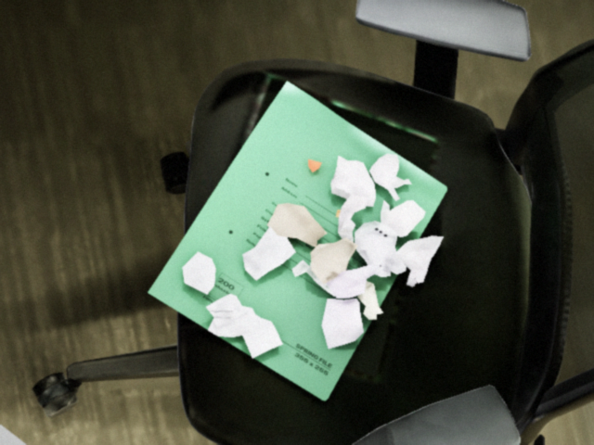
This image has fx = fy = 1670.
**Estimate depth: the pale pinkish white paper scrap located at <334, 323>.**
2.09 m

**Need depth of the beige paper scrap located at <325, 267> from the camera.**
2.10 m

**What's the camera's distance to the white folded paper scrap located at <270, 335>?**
2.06 m

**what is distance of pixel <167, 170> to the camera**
2.62 m

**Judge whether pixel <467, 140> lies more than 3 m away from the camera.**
no

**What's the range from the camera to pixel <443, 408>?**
1.94 m

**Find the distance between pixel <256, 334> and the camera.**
2.06 m

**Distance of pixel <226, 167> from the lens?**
2.16 m

